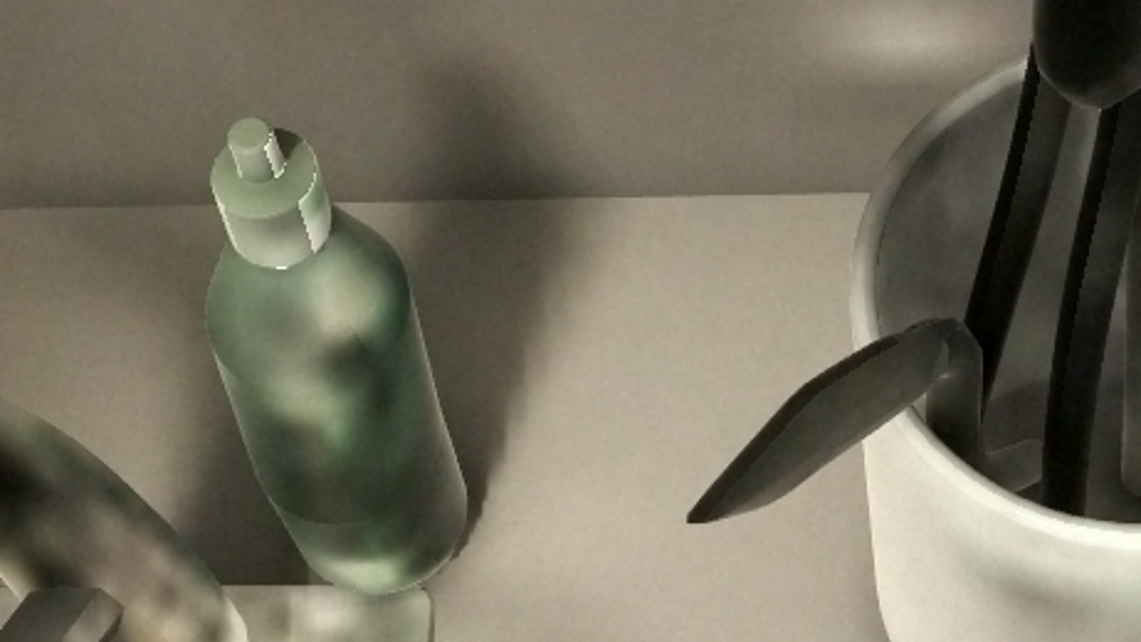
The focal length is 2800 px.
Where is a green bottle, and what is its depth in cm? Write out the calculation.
Pixel: (354, 490)
Edges: (222, 381), (419, 327)
Size in pixels = sqrt((419 - 222)**2 + (381 - 327)**2) = 204 px
Real size ~ 4.9 cm
Distance from the camera = focal length * real size / size in pixels = 2800 * 4.9 / 204 = 67.3 cm
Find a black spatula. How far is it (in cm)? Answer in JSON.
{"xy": [895, 371], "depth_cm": 50.9}
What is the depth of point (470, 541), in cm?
78.1
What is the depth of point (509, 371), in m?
0.801
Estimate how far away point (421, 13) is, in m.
0.730
